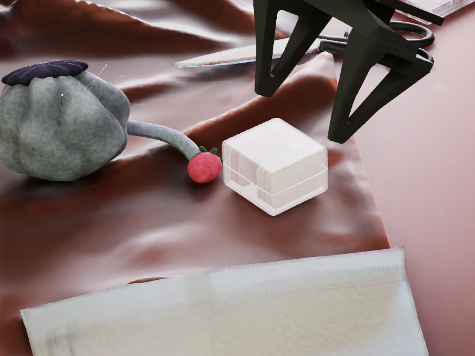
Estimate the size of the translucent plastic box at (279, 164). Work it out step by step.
Real size ~ 7.0 cm
Opposite edges: (229, 187), (323, 144)
Size in pixels = sqrt((323 - 229)**2 + (187 - 144)**2) = 103 px
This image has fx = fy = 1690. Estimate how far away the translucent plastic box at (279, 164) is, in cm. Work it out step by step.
Depth = focal length * real size / size in pixels = 1690 * 7.0 / 103 = 114.9 cm
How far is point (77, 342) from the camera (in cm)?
100.1
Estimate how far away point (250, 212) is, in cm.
112.2
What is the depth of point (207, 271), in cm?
102.8
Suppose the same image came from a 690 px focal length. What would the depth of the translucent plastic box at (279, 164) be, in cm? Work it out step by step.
Depth = focal length * real size / size in pixels = 690 * 7.0 / 103 = 46.9 cm
